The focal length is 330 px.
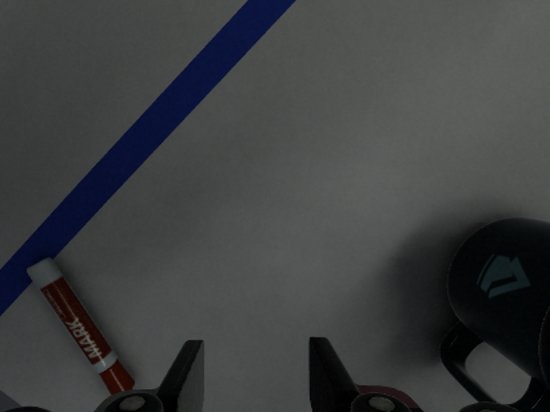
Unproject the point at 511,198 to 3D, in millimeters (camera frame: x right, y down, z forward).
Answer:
(176, -6, 254)

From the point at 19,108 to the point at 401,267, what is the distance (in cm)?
29.5

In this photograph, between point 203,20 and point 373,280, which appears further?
point 373,280

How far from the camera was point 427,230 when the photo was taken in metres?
0.252

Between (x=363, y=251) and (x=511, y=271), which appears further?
(x=363, y=251)

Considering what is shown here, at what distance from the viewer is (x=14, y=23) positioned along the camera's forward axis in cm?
20.4

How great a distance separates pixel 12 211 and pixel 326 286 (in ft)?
0.769

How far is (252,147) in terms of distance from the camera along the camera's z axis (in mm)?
230

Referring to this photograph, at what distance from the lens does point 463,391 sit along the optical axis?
27.5 cm

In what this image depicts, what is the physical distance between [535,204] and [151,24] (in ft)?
1.002

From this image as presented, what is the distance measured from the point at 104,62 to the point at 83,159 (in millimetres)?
68

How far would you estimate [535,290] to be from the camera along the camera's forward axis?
0.184 metres

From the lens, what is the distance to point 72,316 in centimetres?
22.0

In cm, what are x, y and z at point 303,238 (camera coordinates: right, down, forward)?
(2.1, 2.4, 24.4)

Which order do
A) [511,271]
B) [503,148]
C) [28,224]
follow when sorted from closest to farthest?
[511,271] → [28,224] → [503,148]

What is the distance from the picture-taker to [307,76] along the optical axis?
0.227m

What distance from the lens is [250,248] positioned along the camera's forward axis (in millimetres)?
241

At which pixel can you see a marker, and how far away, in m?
(55,282), 0.217 m
